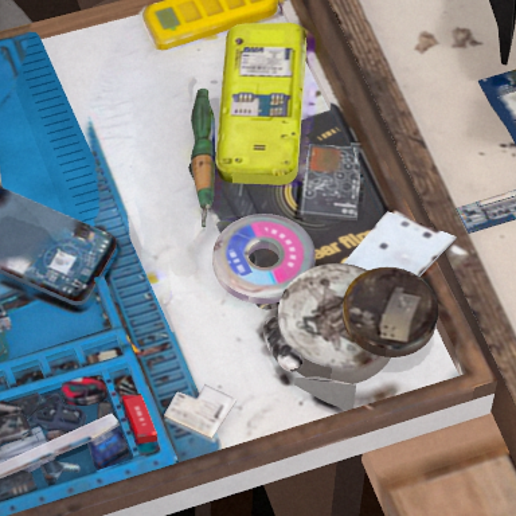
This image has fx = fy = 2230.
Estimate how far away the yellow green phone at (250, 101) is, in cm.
130.5
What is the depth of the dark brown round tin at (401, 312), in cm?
120.8
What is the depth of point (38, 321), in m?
1.23
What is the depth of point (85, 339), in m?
1.22
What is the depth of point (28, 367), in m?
1.22
